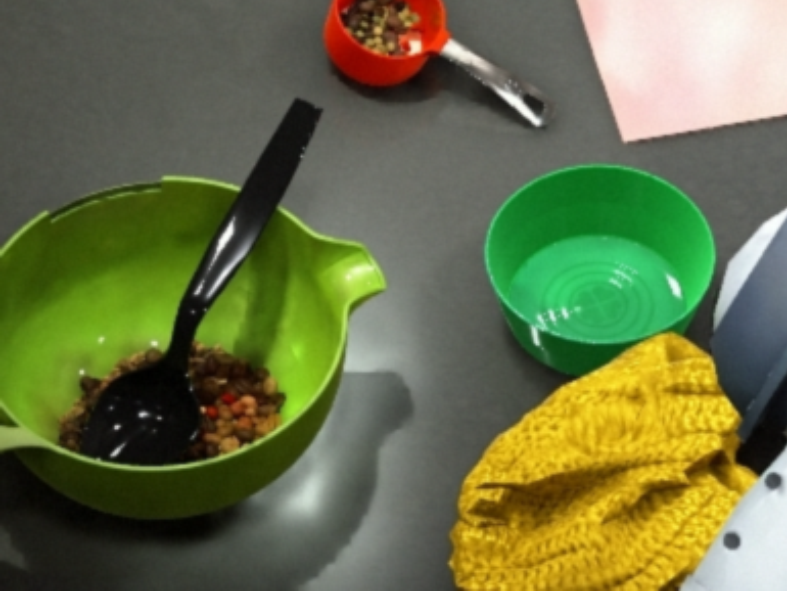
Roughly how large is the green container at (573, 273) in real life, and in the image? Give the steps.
True span ≈ 11.7 cm
Edge pixels: (498, 302), (703, 214)
Span in the image = √((703 − 498)² + (302 − 214)²) = 223 px
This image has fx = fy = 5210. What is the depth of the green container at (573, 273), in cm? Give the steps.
Depth = focal length × true span / span in the image = 5210 × 11.7 / 223 = 273.3 cm
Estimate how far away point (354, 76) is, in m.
2.822
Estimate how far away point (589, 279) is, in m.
2.749
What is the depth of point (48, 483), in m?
2.596
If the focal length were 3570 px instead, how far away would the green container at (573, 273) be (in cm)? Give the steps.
Depth = focal length × true span / span in the image = 3570 × 11.7 / 223 = 187.3 cm
